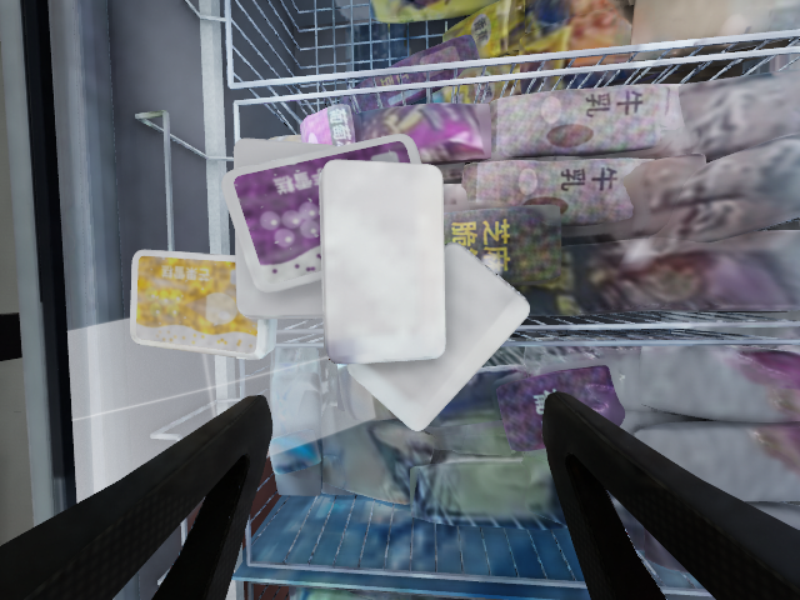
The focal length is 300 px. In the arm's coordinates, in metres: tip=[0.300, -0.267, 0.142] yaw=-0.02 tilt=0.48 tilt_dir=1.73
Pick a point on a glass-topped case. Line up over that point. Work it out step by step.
Glass-topped case: pixel (43, 220)
Going straight down, the gripper lands at: (415, 359)
Error right in the picture ≈ -0.271 m
Error up in the picture ≈ 0.086 m
Picture right, in the arm's axes = (cos(yaw), sin(yaw)) = (cos(-0.02), sin(-0.02)) = (1.000, -0.020)
Picture up, in the arm's axes = (-sin(yaw), cos(yaw)) = (0.020, 1.000)
Move = error right × picture right + error up × picture up = -0.271 × (1.000, -0.020) + 0.086 × (0.020, 1.000) = (-0.269, 0.091) m
Target = tip + move = (0.300, -0.267) + (-0.269, 0.091) = (0.031, -0.176) m
Length of the move = √((-0.269)² + 0.091²) = 0.284 m
Lined up before moving (within 0.02 m)? 0.284 ≥ 0.02, so no
